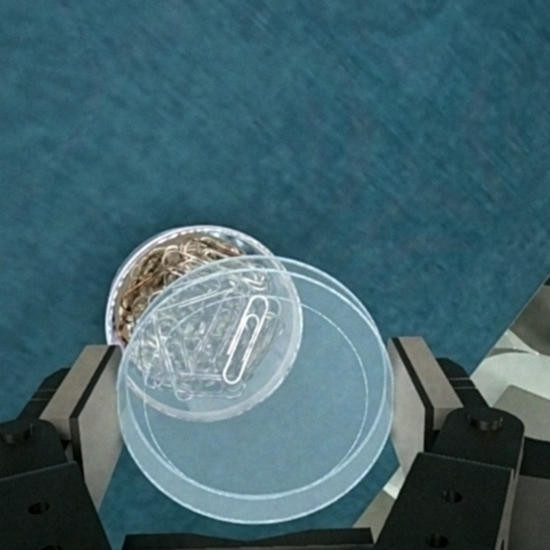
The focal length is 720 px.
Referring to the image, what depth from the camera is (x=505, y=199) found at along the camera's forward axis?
0.877ft

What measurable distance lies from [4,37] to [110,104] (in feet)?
0.125

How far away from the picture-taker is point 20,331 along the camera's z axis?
0.233 metres

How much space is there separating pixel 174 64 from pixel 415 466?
0.597 feet

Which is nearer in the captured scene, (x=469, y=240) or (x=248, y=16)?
(x=248, y=16)

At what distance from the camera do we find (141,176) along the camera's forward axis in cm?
23.8

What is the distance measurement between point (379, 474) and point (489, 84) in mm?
149

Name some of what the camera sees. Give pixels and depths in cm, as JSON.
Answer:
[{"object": "clear round lid", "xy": [275, 391], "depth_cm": 15.1}]

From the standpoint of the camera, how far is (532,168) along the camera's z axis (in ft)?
0.882

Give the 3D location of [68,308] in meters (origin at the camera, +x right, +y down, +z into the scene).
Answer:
(-0.068, 0.011, 0.236)

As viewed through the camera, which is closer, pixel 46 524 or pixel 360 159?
pixel 46 524

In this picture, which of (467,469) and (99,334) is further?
(99,334)

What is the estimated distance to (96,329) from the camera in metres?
0.239

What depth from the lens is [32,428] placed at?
0.114m

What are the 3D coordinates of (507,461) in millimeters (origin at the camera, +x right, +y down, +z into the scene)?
(33, 26, 102)

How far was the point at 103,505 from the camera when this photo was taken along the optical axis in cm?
24.3

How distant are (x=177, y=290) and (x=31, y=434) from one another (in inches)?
1.67

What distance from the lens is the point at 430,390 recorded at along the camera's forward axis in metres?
0.127
